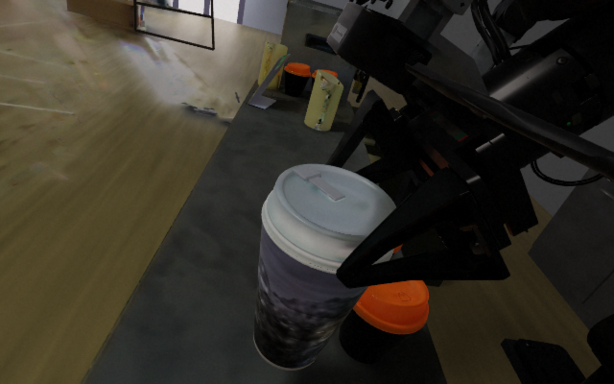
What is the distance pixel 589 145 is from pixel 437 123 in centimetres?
9.6

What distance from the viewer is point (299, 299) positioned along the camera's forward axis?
20.8 centimetres

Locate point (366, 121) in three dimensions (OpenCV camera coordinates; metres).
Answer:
(0.041, -0.049, 0.238)

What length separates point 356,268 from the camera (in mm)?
187

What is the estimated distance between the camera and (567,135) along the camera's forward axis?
0.282 ft

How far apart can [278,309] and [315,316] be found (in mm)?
24

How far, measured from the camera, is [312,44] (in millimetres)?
1182

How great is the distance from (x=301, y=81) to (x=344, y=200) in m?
0.972

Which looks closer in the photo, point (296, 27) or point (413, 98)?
point (413, 98)

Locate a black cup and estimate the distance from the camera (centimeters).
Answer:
(359, 346), 35.4 centimeters

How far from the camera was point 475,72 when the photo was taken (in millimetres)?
157

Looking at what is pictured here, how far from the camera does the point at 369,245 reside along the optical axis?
17.3 centimetres

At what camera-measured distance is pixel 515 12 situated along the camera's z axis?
668 mm

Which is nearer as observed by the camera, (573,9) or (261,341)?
(573,9)

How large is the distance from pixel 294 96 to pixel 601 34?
1.029 m

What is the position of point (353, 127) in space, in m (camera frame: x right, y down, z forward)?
(0.033, -0.046, 0.244)

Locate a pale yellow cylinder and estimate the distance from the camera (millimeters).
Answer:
(320, 113), 915 millimeters

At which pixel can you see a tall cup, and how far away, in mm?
[281, 321], 229 mm

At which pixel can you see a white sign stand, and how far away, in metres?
(259,101), 1.022 metres

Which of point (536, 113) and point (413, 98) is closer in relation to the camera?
point (536, 113)

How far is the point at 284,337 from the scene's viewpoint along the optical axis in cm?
23.8
